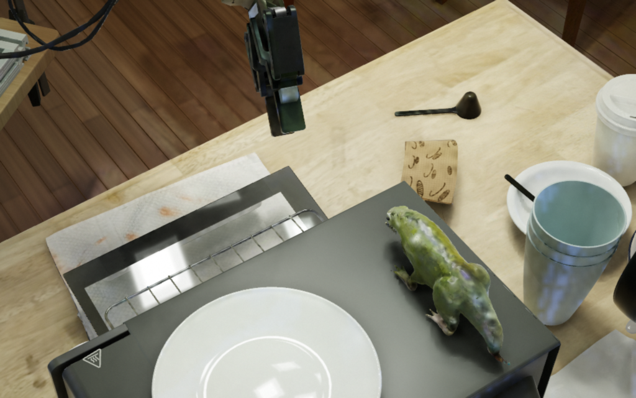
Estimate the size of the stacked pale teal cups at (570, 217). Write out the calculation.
True size: about 9.2 cm
Endpoints: (531, 217), (626, 217)
Size in the image = 626 - 531 = 95 px
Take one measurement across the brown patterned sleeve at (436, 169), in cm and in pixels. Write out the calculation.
True size: about 6.3 cm
Endpoints: (403, 166), (456, 172)
Size in the image = sqrt((456 - 403)^2 + (172 - 166)^2) = 53 px
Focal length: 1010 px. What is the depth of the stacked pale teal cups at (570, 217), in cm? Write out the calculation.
Distance from the camera = focal length * true size / size in the image = 1010 * 9.2 / 95 = 97.8 cm
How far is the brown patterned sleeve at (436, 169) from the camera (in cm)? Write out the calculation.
Distance from the camera = focal length * true size / size in the image = 1010 * 6.3 / 53 = 120.1 cm
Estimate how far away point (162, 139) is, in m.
2.53
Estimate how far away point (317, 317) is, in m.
0.82
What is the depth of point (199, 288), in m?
0.85
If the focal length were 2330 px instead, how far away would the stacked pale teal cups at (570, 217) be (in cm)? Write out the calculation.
Distance from the camera = focal length * true size / size in the image = 2330 * 9.2 / 95 = 225.6 cm
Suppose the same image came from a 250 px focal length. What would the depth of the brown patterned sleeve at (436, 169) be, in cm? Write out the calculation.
Distance from the camera = focal length * true size / size in the image = 250 * 6.3 / 53 = 29.7 cm
